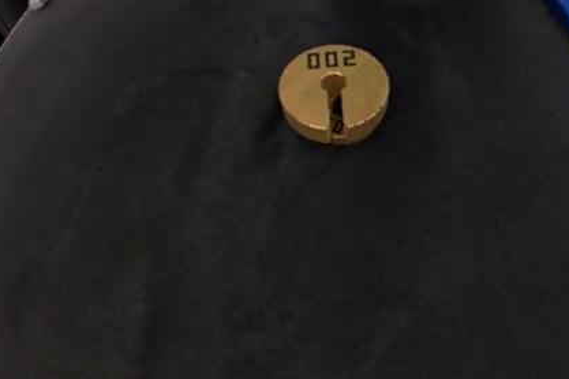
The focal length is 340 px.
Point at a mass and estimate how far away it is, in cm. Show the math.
Pixel: (298, 92)
Endpoints: (278, 94), (388, 94)
Span in pixels = 388 - 278 = 110 px
Actual span ≈ 5.0 cm
Depth = focal length · actual span / span in pixels = 340 · 5.0 / 110 = 15.5 cm
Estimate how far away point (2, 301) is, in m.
0.129
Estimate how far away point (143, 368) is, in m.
0.116
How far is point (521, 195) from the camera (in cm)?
14.2
